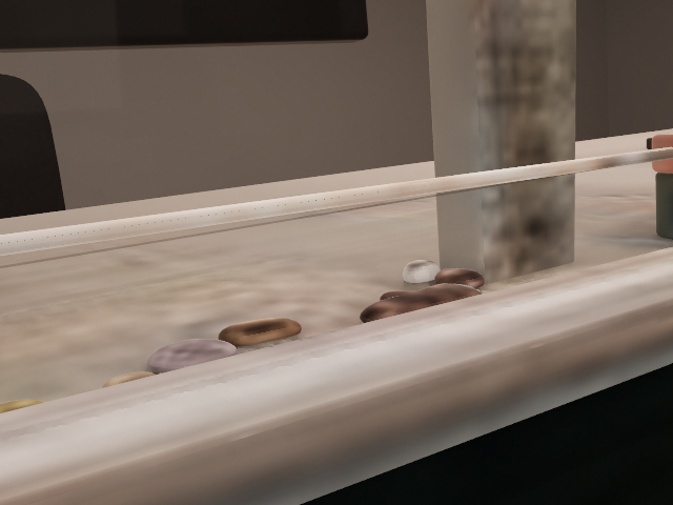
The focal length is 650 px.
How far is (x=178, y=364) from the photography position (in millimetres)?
266

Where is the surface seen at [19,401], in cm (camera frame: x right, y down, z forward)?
(-11.7, 5.5, 23.9)

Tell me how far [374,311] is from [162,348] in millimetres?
98

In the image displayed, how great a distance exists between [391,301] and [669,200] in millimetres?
225

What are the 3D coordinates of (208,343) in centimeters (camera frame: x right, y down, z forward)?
(-5.6, 4.0, 28.3)

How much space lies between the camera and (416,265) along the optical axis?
0.379 m

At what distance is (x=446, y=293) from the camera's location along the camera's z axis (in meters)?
0.320

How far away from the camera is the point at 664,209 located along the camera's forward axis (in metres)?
0.426

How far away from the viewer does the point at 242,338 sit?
0.292 m

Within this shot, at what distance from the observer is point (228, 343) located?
285mm

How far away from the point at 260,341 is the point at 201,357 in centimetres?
3.3

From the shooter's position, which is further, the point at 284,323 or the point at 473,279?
the point at 473,279

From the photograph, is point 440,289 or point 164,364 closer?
point 164,364

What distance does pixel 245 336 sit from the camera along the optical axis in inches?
11.51

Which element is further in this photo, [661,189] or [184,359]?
[661,189]

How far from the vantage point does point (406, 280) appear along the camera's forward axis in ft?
1.246
